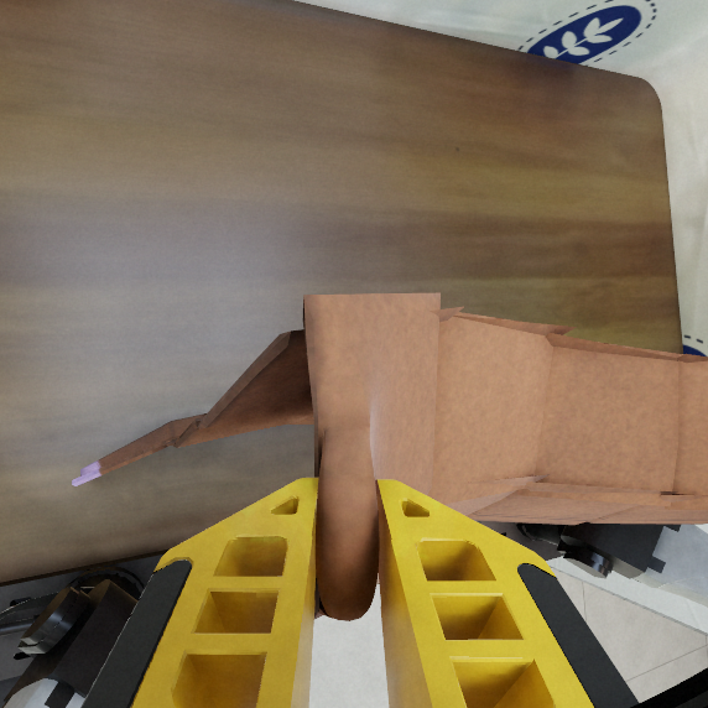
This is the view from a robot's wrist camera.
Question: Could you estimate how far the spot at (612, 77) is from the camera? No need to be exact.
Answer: 67 cm, roughly.

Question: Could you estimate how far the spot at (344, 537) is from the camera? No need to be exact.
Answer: 9 cm, roughly.

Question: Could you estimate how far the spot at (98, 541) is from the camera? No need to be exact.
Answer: 37 cm, roughly.

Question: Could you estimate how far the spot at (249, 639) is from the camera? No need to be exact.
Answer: 6 cm, roughly.

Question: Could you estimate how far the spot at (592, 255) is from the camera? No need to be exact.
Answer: 63 cm, roughly.

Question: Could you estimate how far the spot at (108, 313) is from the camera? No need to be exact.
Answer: 39 cm, roughly.

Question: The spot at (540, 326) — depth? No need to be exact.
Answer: It's 22 cm away.

